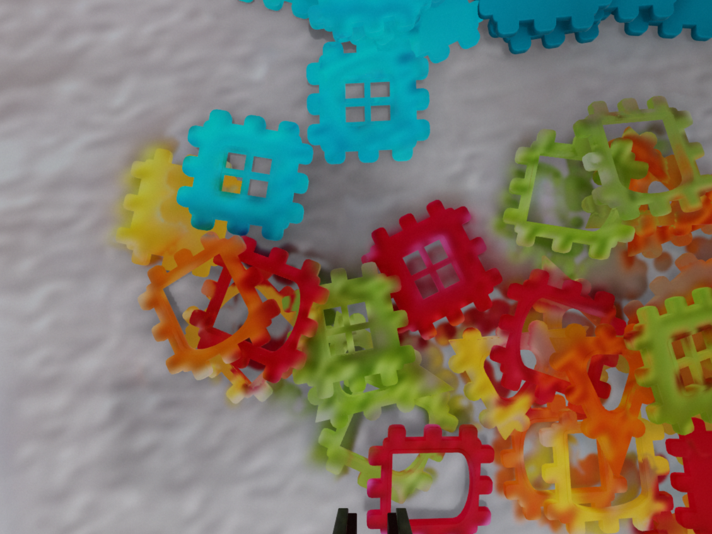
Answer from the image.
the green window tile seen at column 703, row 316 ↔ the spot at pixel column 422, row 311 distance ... 4.6 in.
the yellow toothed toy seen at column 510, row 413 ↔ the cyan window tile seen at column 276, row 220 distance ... 5.2 in.
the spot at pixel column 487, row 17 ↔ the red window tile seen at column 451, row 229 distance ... 3.8 in.
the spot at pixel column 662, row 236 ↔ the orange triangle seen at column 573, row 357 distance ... 2.8 in.
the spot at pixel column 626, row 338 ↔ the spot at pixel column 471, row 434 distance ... 3.0 in.
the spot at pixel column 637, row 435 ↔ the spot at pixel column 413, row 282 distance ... 4.4 in.
